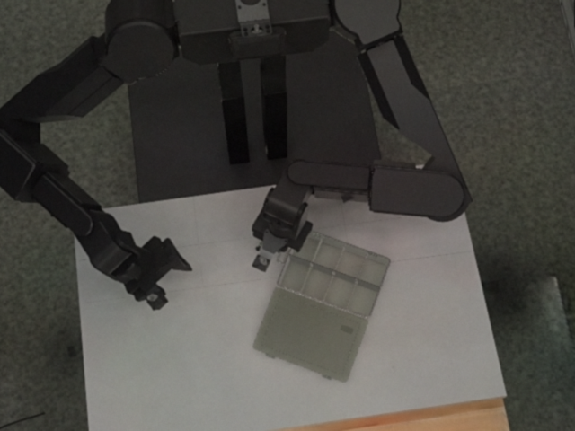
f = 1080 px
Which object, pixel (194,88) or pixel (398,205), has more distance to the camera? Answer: Pixel (194,88).
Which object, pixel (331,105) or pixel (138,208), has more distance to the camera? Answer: Pixel (331,105).
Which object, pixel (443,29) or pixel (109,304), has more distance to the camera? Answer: Pixel (443,29).
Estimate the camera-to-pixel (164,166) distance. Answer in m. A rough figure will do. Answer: Roughly 2.7m.
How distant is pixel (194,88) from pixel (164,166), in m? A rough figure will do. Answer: Roughly 0.2m.
